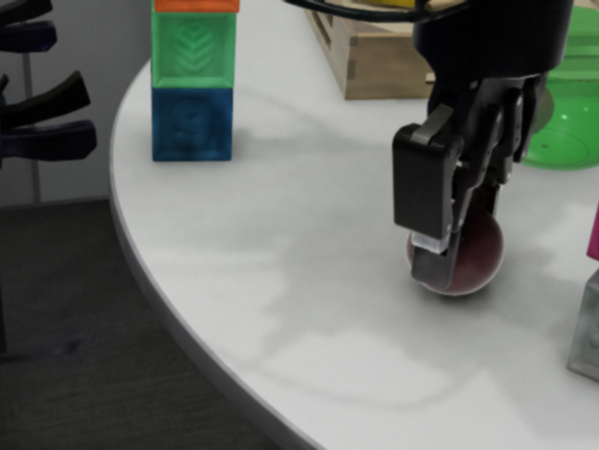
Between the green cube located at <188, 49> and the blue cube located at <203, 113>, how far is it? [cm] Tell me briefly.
roughly 4.5 centimeters

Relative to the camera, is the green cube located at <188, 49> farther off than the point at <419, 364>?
yes

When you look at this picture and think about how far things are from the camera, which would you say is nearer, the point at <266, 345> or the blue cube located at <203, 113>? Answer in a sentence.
The point at <266, 345> is closer to the camera.

